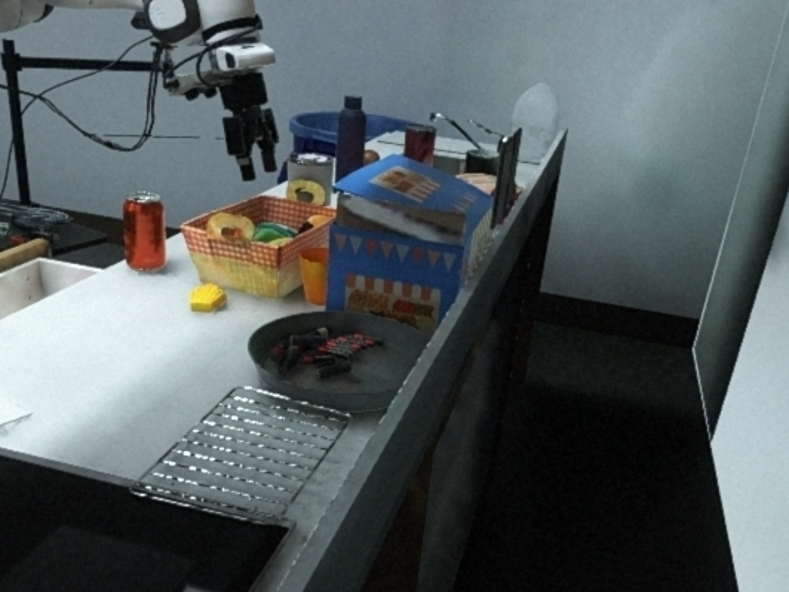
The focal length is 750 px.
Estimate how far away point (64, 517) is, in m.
0.680
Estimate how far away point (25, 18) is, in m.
1.348
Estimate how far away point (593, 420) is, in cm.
269.7
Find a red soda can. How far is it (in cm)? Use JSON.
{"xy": [146, 221], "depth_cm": 121.9}
